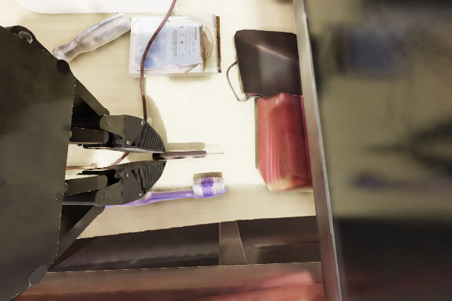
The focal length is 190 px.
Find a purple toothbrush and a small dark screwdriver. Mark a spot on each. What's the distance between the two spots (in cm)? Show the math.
Purple toothbrush: at (217, 188), depth ≈ 18.0 cm
Small dark screwdriver: at (202, 153), depth ≈ 17.8 cm
Gap in the image plane ≈ 3.7 cm
Depth gap = 18.0 − 17.8 = 0.2 cm
Straight-line distance = √(gap in the image plane² + depth gap²) = √(3.7² + 0.2²) = 3.7 cm
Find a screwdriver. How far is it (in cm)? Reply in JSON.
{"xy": [78, 44], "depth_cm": 20.4}
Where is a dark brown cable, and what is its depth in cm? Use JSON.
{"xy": [140, 83], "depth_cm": 19.9}
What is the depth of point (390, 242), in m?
0.089
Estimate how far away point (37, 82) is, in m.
0.062
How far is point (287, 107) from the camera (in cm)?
18.0
